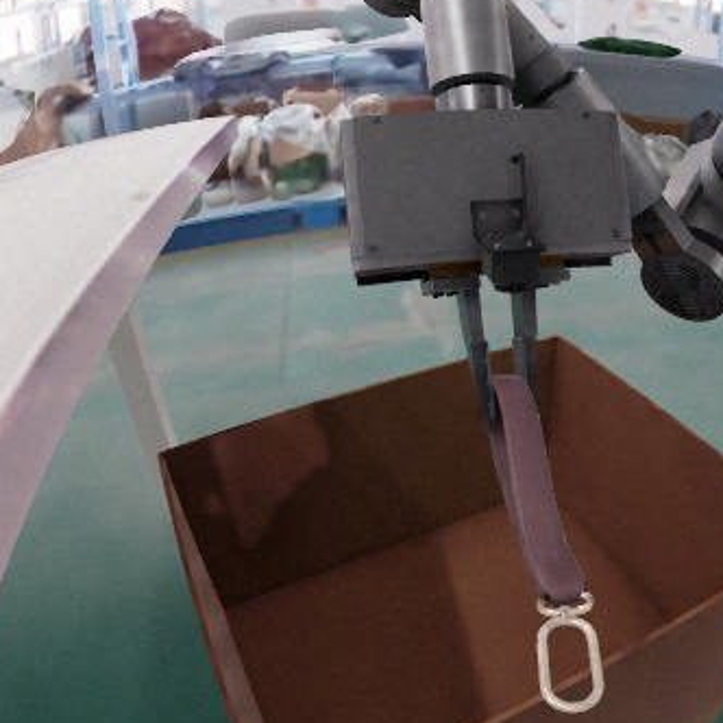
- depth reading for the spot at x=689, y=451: 57 cm.
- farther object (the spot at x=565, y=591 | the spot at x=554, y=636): The spot at x=554, y=636.
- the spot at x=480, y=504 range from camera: 84 cm.
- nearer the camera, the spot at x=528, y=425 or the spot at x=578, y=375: The spot at x=528, y=425.
